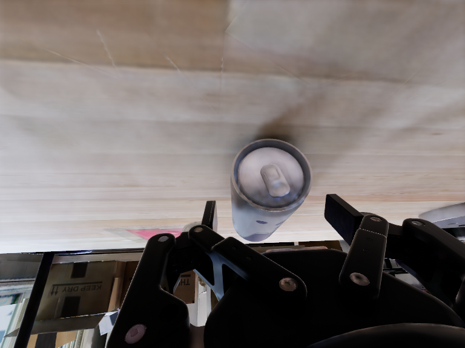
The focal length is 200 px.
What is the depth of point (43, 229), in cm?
35.6
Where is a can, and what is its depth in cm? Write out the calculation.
Position in the image: (269, 193)
Endpoints: (234, 158), (291, 215)
Apparent size = √((291 - 234)² + (215 - 158)²) = 81 px
Physical size ≈ 5.1 cm
Distance = focal length × physical size / apparent size = 200 × 5.1 / 81 = 12.6 cm
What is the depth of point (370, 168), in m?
0.19
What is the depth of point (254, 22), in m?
0.07
